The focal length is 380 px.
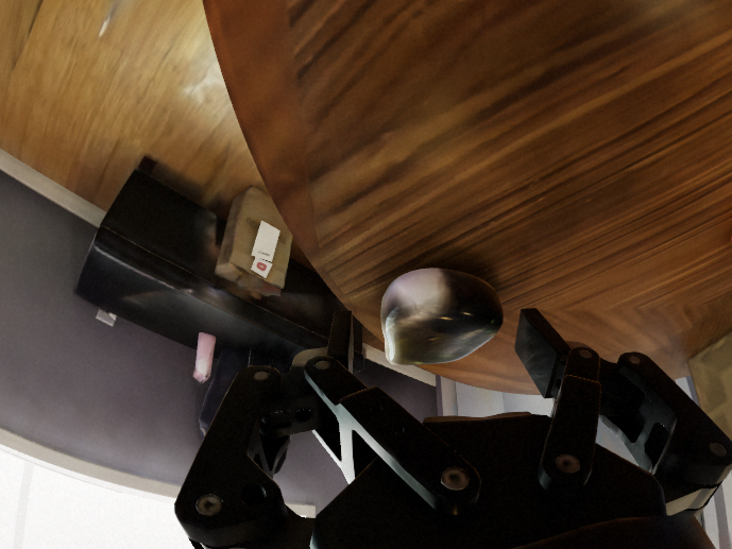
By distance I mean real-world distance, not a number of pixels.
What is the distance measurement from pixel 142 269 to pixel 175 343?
53.0 centimetres

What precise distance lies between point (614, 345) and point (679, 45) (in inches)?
8.26

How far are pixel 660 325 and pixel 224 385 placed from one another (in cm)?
148.2

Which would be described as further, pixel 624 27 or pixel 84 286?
pixel 84 286

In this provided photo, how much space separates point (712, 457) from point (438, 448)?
74 millimetres

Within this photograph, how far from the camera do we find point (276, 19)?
0.07 m

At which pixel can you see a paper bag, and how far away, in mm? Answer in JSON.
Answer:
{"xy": [266, 229], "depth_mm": 1298}

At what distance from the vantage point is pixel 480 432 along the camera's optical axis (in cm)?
8.7

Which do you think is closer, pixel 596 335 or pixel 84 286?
pixel 596 335

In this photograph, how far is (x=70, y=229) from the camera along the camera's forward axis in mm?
1304

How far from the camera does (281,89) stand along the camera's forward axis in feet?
0.29

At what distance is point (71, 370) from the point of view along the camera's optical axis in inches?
43.94

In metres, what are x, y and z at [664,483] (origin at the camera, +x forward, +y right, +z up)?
(0.067, 0.077, -0.054)

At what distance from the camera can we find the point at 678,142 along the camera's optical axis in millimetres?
91

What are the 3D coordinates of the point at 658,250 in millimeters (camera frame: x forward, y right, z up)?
(137, 130, 12)

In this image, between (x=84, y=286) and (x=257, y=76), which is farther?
(x=84, y=286)

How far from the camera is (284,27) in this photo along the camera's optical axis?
0.07 metres

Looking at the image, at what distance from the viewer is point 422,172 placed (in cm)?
11.2
